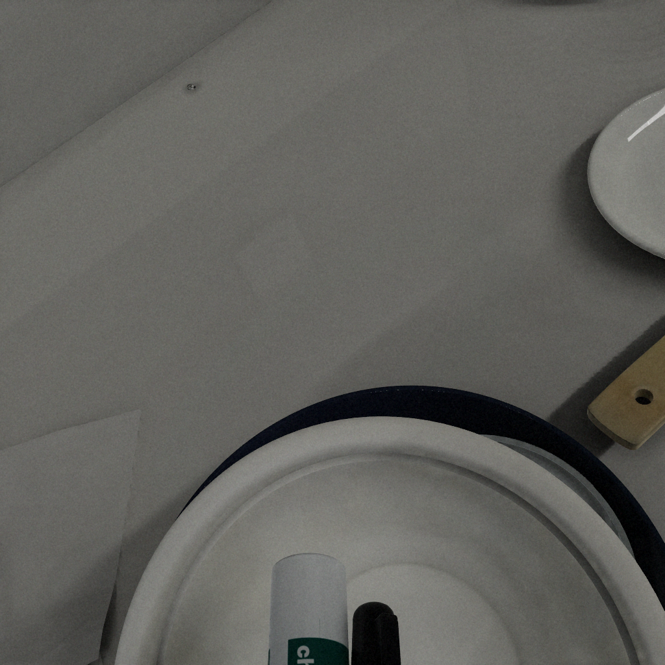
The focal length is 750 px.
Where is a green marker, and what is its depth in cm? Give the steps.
Pixel: (314, 627)
Edge pixels: (270, 608), (347, 608)
Apparent size = 347 − 270 = 77 px
Physical size ≈ 1.7 cm
Depth = focal length × physical size ÷ apparent size = 750 × 1.7 ÷ 77 = 16.6 cm
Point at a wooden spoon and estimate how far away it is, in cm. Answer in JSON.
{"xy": [625, 427], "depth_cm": 28.9}
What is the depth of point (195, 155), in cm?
48.0
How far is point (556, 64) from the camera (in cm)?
44.4
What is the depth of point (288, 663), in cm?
15.1
